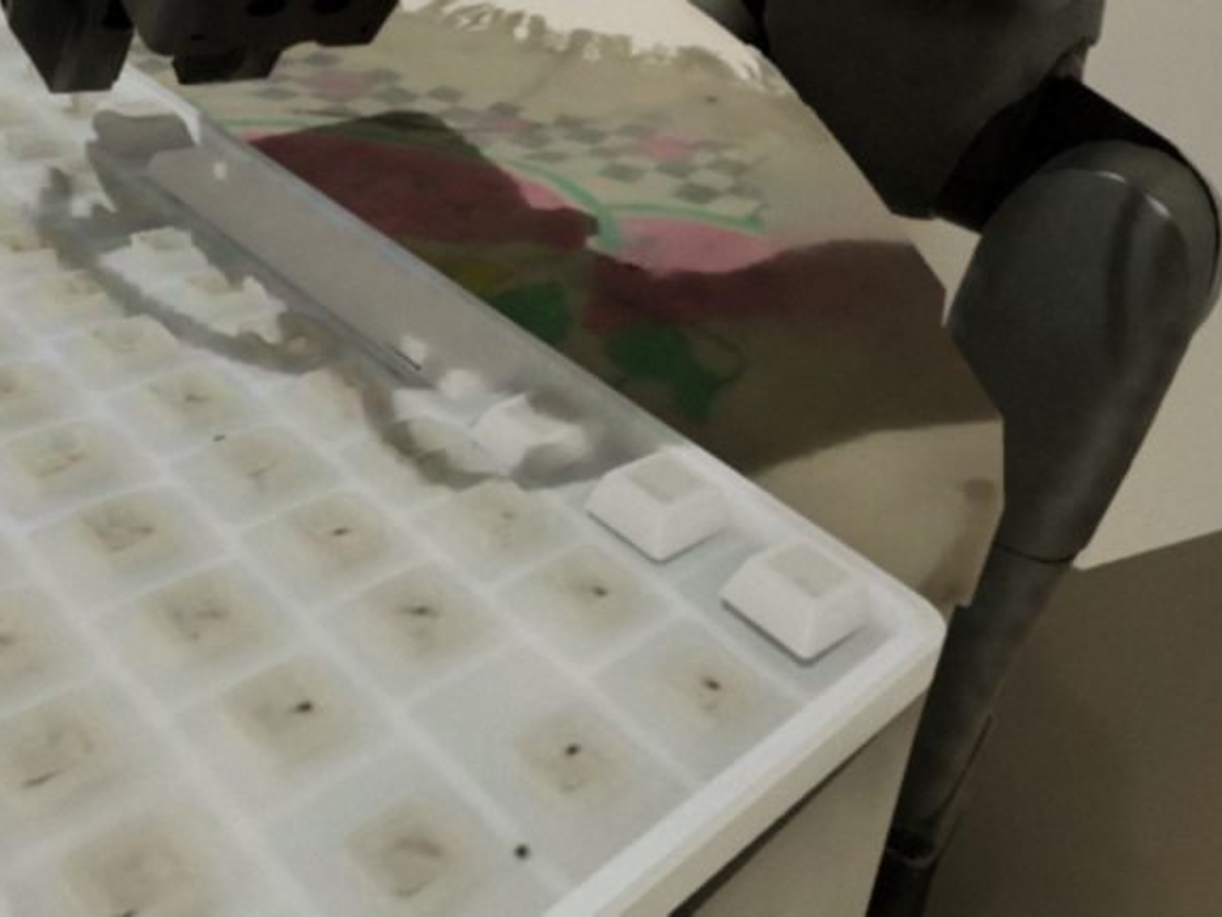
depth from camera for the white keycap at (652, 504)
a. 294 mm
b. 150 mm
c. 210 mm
b.
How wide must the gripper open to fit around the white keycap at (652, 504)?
17 mm.
